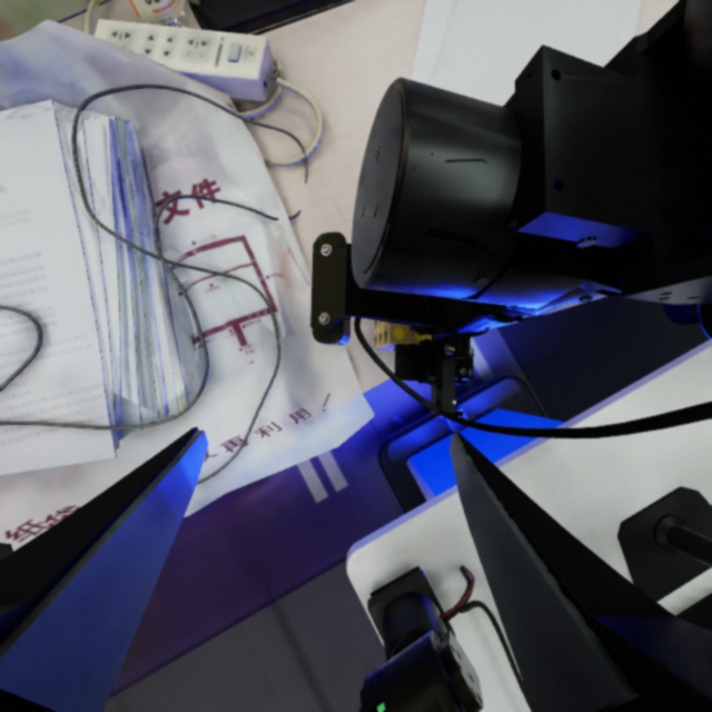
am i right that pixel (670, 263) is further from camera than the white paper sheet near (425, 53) Nope.
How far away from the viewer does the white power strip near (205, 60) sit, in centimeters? 31.6 centimeters.
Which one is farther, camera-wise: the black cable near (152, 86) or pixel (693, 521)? Pixel (693, 521).
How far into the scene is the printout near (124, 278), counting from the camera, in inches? 10.8 inches.
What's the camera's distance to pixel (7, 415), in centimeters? 25.6 centimeters.
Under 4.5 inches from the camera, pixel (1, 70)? Nope.
